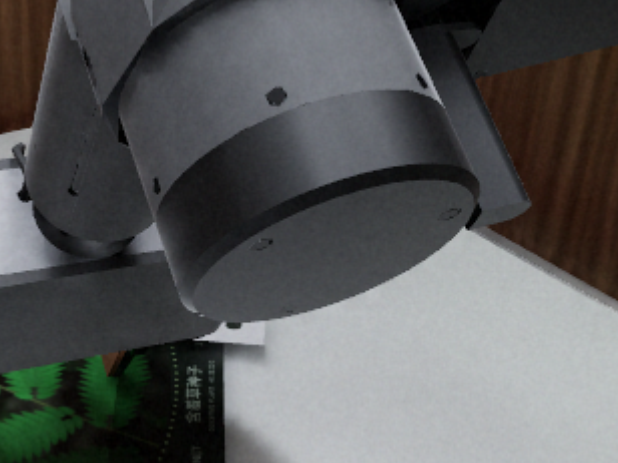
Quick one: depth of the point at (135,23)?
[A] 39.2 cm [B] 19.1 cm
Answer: [B]
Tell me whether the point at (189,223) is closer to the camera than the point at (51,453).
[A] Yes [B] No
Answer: [A]
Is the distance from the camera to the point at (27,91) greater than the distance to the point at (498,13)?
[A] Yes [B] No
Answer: [A]
